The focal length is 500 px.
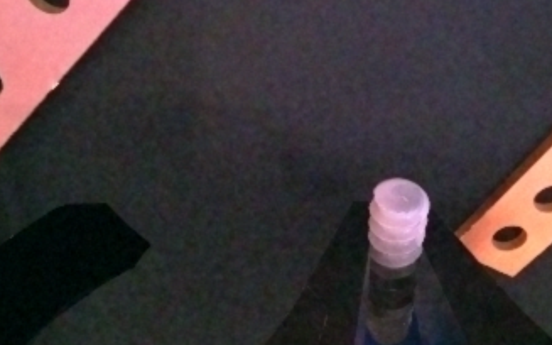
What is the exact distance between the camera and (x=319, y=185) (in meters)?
0.168

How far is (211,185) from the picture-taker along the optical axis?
173mm

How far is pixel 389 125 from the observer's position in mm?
151

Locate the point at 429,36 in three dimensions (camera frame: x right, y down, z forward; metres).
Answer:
(0.042, -0.037, 0.133)

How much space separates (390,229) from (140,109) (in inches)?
3.64

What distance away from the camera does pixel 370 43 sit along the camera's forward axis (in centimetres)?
13.6

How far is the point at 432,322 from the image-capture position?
0.099 metres

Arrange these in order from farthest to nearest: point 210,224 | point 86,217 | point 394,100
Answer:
point 210,224, point 394,100, point 86,217

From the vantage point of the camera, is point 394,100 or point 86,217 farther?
point 394,100

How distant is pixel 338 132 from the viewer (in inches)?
6.08

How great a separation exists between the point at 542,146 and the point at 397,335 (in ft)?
0.246

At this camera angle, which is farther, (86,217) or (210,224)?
(210,224)

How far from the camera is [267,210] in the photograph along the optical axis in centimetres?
17.7

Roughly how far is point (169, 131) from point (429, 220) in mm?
87

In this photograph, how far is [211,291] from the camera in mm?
206

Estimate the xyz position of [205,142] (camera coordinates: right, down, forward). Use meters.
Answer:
(-0.021, -0.009, 0.163)

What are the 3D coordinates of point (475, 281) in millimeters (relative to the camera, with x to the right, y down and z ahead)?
(37, 20, 90)

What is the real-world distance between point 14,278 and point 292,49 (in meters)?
0.128

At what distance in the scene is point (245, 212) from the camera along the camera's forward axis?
7.03 inches

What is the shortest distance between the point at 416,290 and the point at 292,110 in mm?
66

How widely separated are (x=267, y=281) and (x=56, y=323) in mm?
94

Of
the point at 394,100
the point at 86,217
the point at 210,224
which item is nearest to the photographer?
the point at 86,217
